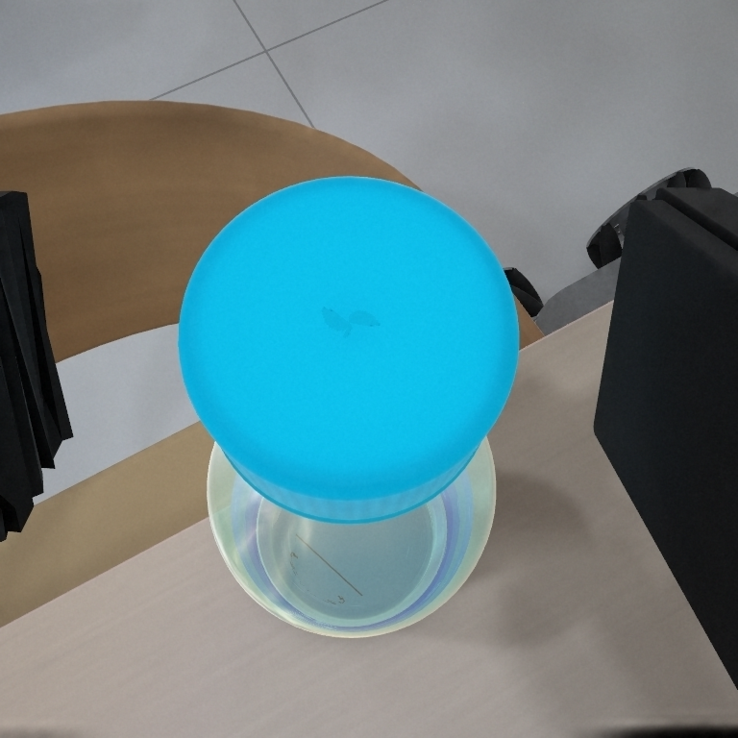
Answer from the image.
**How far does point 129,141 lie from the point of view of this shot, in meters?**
About 0.358 meters from the camera.

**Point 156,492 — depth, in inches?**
Roughly 23.4 inches from the viewpoint.

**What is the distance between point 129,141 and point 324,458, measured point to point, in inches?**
I'd say 13.2 inches.

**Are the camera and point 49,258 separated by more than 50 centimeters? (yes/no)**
no

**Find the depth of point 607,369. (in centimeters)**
It's 8.3 centimeters away.

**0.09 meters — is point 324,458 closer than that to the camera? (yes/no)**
yes

